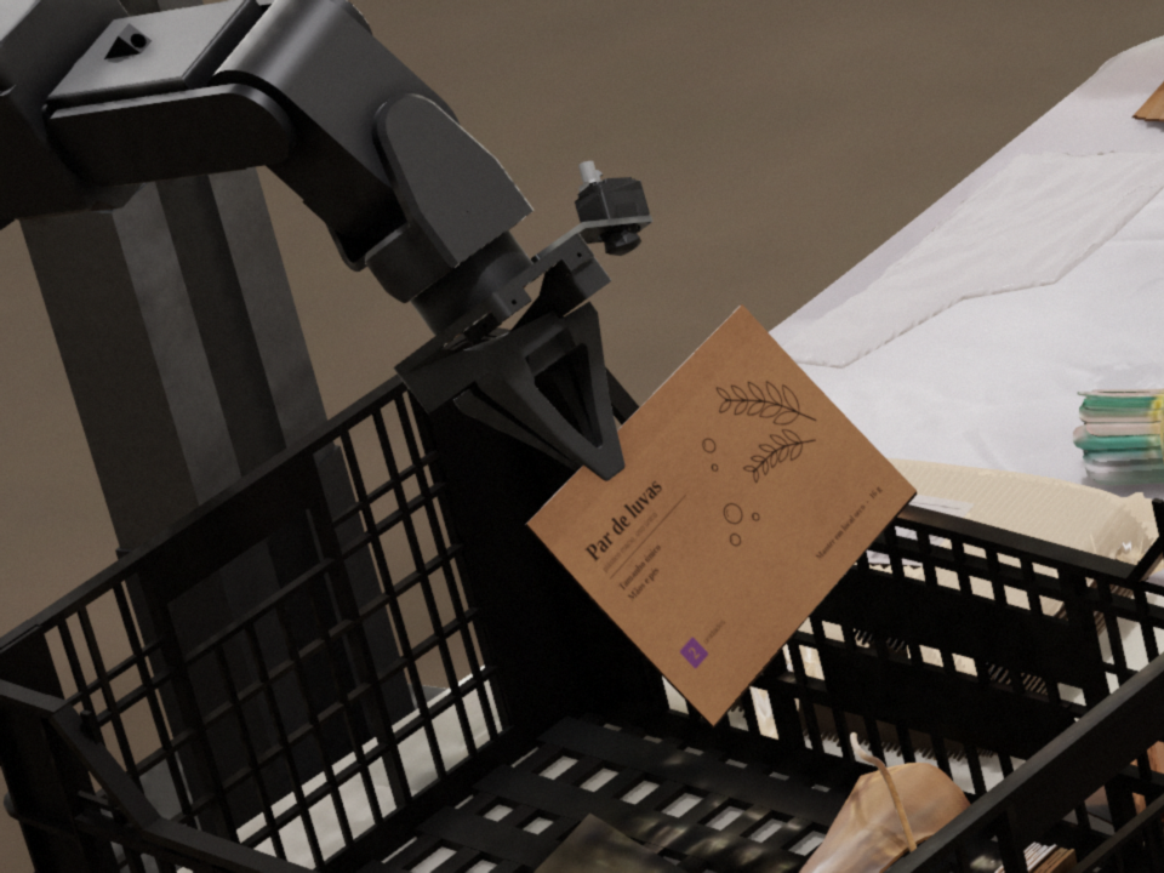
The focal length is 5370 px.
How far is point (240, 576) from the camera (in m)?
3.382
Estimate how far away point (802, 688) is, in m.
2.776
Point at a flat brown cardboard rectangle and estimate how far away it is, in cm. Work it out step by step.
Location: (768, 528)
Edge pixels: (628, 418), (818, 605)
Apparent size = sqrt((818 - 628)^2 + (605 - 418)^2) = 267 px
Physical size ≈ 12.7 cm
Depth = focal length * physical size / apparent size = 5370 * 12.7 / 267 = 255.4 cm
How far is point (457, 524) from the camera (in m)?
2.834
